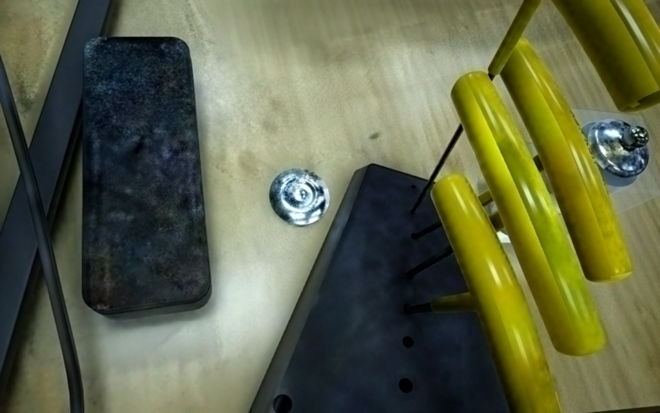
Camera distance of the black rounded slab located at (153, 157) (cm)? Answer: 19.9 cm.
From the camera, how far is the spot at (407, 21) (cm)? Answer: 29.7 cm.
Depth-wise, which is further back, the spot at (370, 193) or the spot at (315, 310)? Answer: The spot at (370, 193).
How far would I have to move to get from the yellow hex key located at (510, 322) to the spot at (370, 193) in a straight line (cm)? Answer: 12.2 cm.
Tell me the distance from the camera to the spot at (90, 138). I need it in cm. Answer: 19.6 cm.
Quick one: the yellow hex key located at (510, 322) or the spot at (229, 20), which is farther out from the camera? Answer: The spot at (229, 20).
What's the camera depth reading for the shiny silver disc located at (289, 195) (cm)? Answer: 23.5 cm.
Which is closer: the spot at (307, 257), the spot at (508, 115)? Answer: The spot at (508, 115).
